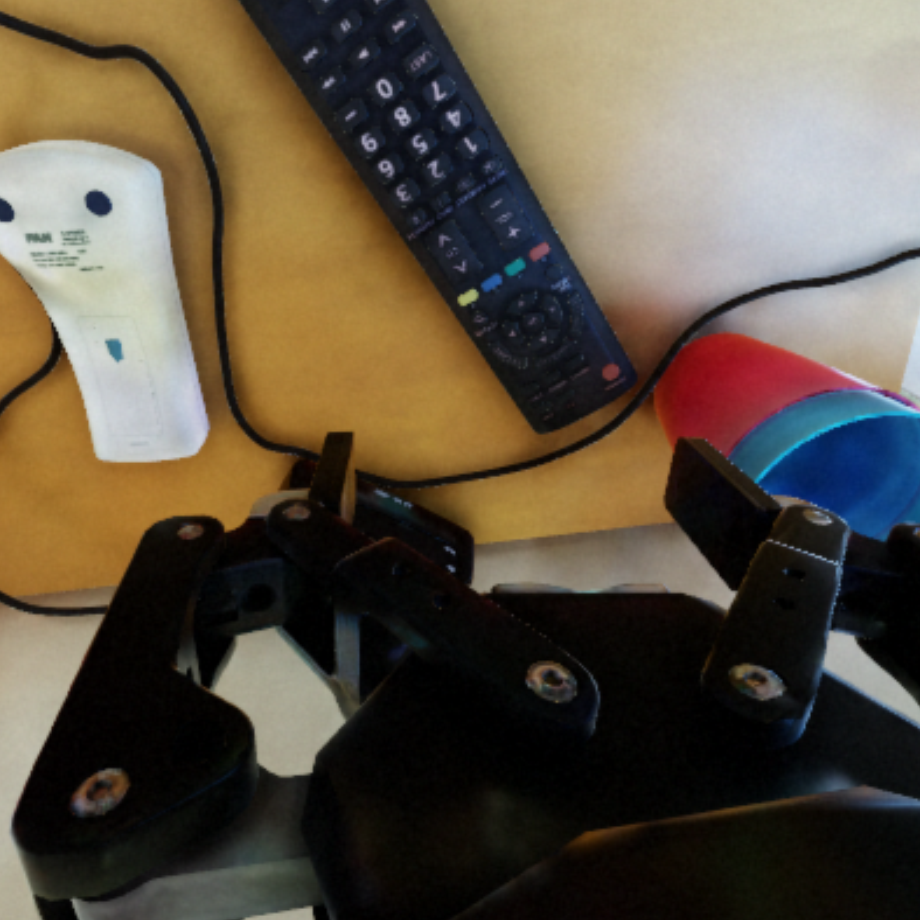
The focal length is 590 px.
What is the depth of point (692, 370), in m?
0.25
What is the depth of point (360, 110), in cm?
20.6
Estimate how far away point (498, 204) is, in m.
0.22
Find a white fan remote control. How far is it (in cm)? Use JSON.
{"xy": [71, 197], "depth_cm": 20.0}
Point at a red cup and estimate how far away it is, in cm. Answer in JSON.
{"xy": [697, 400], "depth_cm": 23.1}
